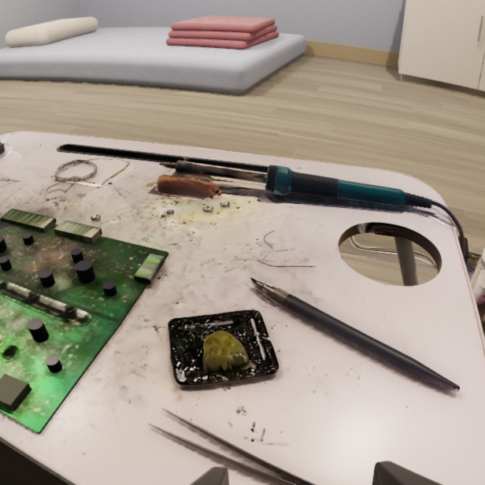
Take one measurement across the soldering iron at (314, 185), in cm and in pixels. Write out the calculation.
Real span ≈ 24.3 cm
Opposite edges: (175, 162), (432, 205)
Span in pixels = sqrt((432 - 175)^2 + (205 - 162)^2) = 261 px
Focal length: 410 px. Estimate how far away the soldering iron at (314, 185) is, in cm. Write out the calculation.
Distance from the camera = focal length * real span / span in pixels = 410 * 24.3 / 261 = 38.2 cm
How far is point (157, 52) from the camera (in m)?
1.679
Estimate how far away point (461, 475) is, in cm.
15.1
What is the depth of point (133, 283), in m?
0.259
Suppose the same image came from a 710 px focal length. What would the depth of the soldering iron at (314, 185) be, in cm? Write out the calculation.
Distance from the camera = focal length * real span / span in pixels = 710 * 24.3 / 261 = 66.1 cm
